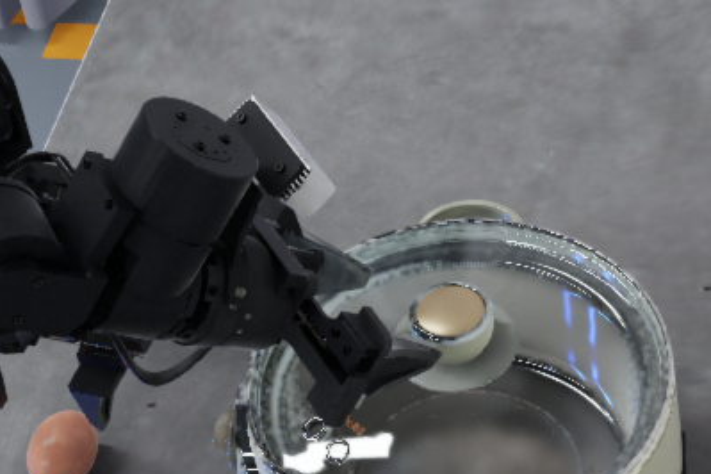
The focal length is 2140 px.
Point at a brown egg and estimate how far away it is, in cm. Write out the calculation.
Location: (73, 455)
Opposite edges: (28, 450), (97, 450)
Size in the image = 97 − 28 = 69 px
True size ≈ 4.4 cm
Depth = focal length × true size / size in the image = 2140 × 4.4 / 69 = 136.5 cm
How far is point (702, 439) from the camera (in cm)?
130.5
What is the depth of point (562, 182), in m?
1.47
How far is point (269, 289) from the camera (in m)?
1.06
